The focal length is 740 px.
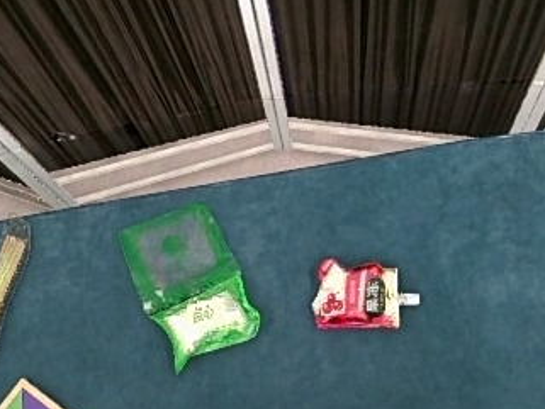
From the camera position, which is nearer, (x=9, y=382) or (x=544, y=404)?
(x=544, y=404)

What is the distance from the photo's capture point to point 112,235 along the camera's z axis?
1051mm

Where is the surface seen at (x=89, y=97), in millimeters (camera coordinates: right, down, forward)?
(-350, -207, 1437)

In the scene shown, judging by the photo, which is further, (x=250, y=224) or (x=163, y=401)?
(x=250, y=224)

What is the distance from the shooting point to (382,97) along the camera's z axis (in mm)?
1521

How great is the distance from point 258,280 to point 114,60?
56.0cm

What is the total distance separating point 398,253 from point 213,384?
0.960 feet

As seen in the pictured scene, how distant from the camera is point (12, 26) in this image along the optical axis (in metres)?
1.188

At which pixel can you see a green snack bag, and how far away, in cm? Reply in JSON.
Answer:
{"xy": [182, 258], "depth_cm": 102.3}

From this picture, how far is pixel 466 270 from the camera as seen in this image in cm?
98.3

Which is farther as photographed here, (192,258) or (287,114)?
(287,114)

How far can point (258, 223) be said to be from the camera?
1.035 metres

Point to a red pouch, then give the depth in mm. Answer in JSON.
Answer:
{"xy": [365, 301], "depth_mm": 955}

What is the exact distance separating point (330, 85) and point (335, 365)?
71.6 centimetres

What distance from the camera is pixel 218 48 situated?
1389mm

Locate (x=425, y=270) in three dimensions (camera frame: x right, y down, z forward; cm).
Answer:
(20.6, 8.9, 98.9)

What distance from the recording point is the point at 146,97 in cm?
149.0

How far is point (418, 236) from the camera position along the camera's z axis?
1005 mm

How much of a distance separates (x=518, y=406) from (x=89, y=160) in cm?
109.4
